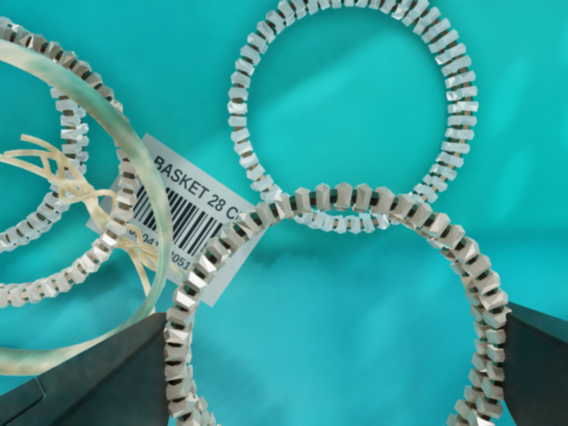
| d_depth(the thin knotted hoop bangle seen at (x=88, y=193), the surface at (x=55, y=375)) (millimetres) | 56 |
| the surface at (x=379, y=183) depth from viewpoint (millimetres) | 152 |
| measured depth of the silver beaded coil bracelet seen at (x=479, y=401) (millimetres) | 103 |
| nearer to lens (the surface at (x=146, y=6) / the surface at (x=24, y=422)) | surface at (x=24, y=422) |
